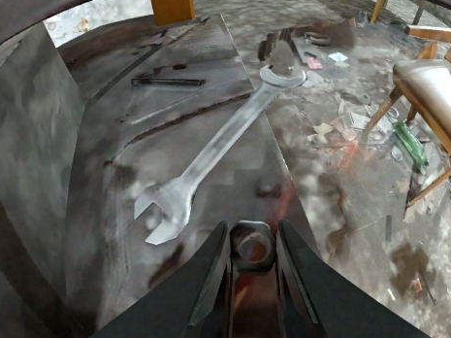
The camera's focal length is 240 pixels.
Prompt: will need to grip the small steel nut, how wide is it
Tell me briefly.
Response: I'd put it at 1.7 cm.

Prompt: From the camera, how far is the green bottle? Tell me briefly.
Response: Close to 110.5 cm.

